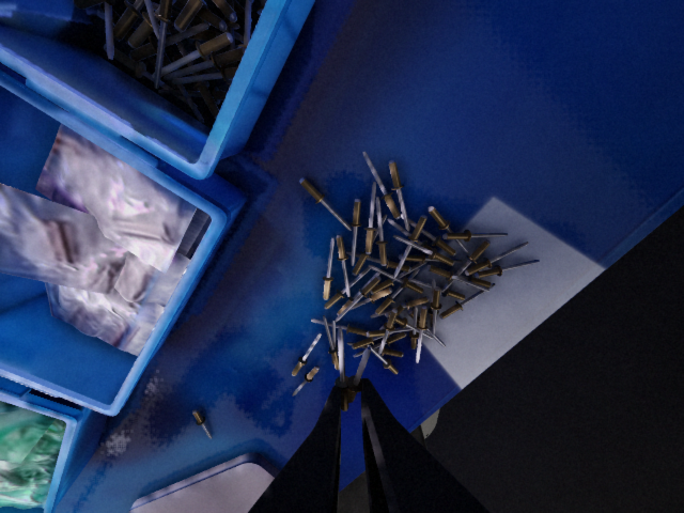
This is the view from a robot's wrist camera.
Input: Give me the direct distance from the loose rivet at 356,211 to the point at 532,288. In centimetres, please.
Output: 13.2
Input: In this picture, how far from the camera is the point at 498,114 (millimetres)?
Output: 139
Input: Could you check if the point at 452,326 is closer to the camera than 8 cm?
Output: nope
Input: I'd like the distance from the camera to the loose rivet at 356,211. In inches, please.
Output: 6.0
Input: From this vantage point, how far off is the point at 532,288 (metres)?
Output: 0.180
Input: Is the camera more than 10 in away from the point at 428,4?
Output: nope
